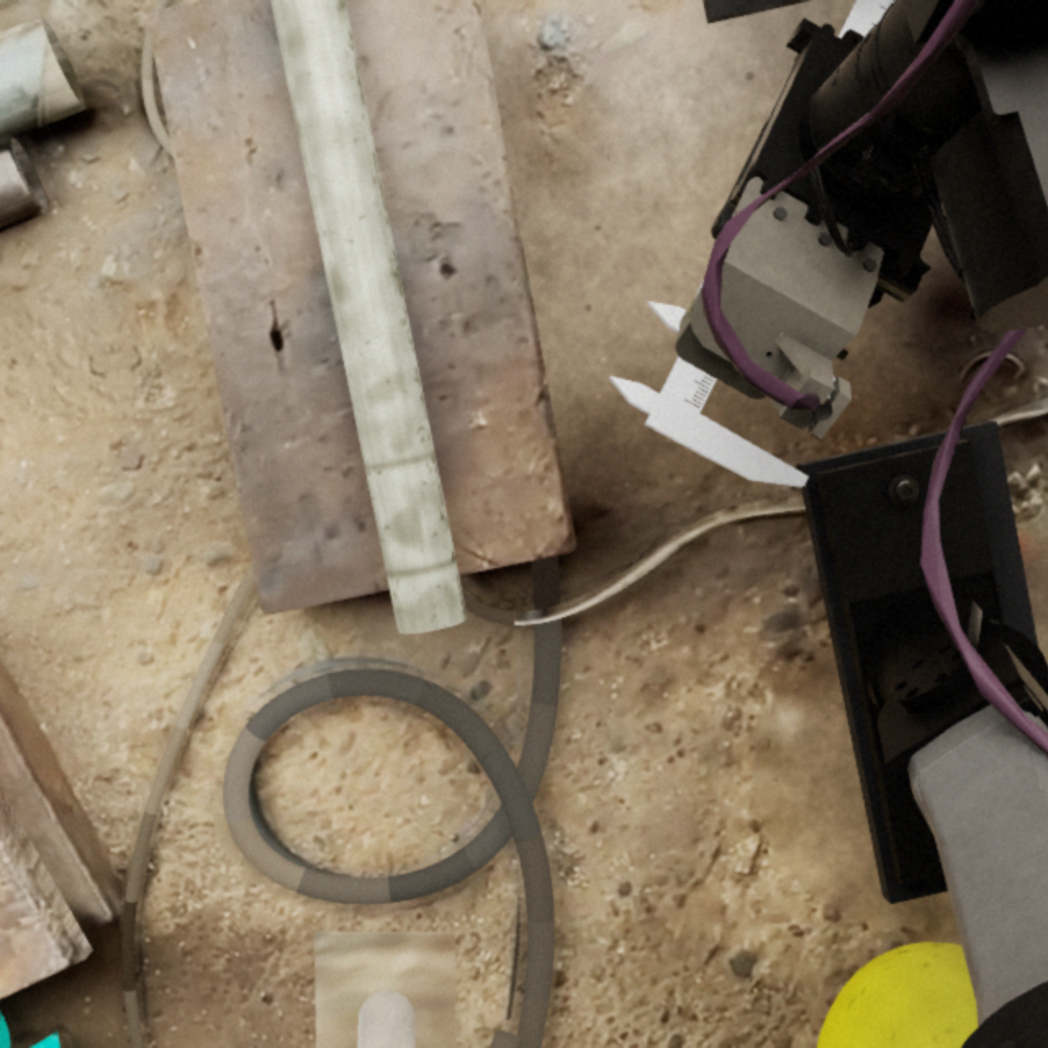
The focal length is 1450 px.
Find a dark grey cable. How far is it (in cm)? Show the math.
Position in the image: (516, 822)
Edge pixels: (227, 825), (541, 832)
Size in the image = sqrt((541 - 227)^2 + (832 - 825)^2) = 314 px
Actual size: about 16.4 cm
Depth = focal length * actual size / size in the image = 1450 * 16.4 / 314 = 75.7 cm
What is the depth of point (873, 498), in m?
0.69
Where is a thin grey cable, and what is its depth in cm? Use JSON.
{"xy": [167, 757], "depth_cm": 76.0}
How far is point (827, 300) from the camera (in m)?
0.53
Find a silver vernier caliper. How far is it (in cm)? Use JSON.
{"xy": [680, 418], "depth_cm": 65.3}
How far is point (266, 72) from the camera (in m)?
0.67
